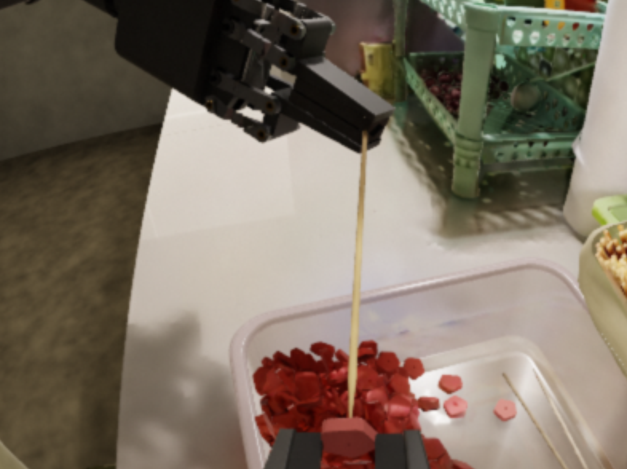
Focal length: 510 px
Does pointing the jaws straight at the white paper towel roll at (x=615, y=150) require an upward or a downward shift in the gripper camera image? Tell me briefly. The answer is up.
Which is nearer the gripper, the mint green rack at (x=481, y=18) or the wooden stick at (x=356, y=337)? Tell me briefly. It's the wooden stick that's closer.
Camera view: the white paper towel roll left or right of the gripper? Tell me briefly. Pretty sure it's right.
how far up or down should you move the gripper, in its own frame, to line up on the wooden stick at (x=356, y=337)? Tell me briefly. The gripper should go 2.3 cm up.
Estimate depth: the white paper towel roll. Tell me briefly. Somewhere near 40.8 cm.
